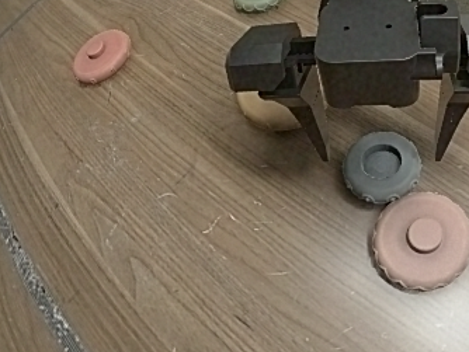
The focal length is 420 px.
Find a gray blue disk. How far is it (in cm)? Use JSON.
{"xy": [370, 174], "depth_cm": 31.8}
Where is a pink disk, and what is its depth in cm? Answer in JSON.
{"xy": [436, 226], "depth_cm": 27.8}
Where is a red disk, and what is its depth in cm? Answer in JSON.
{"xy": [98, 68], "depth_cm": 45.9}
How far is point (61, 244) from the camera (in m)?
0.362
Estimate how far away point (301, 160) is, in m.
0.358
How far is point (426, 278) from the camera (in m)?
0.269
